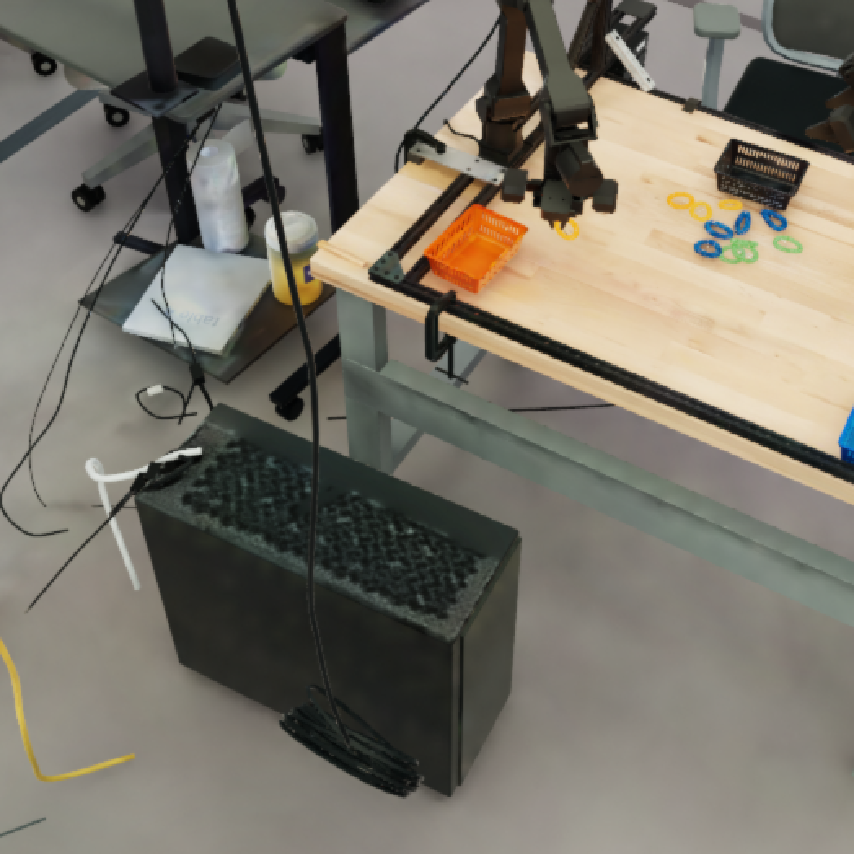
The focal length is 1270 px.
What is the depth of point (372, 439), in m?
2.46
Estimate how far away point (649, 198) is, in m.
2.31
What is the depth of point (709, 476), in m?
2.90
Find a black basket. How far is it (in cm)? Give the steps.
Location: (779, 198)
Edges: (717, 161), (799, 187)
Span in pixels = √((799 - 717)² + (187 - 161)²) = 86 px
Physical span ≈ 16.4 cm
Depth = focal length · physical span / span in pixels = 1270 · 16.4 / 86 = 242.2 cm
